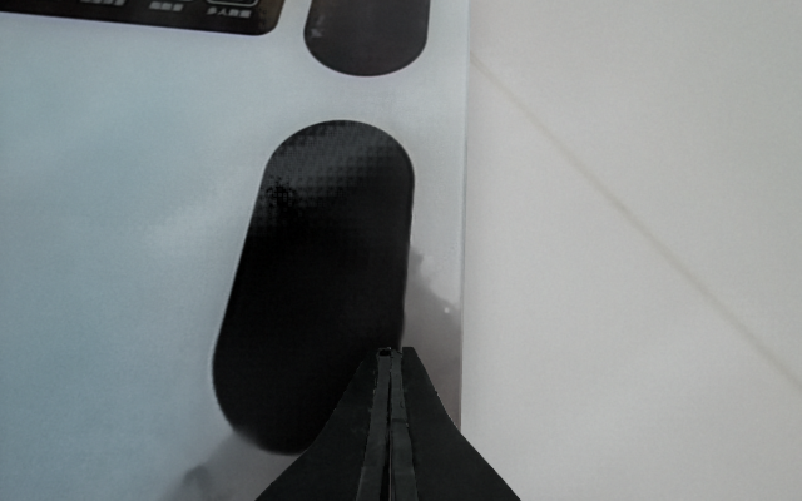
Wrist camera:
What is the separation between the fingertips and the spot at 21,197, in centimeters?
11.9 centimeters

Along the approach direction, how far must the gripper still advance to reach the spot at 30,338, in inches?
0.3 inches

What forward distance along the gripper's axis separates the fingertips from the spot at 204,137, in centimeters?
6.2 centimeters

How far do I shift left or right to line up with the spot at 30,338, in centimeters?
9.1 centimeters left

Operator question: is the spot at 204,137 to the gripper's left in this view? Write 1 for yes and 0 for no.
1

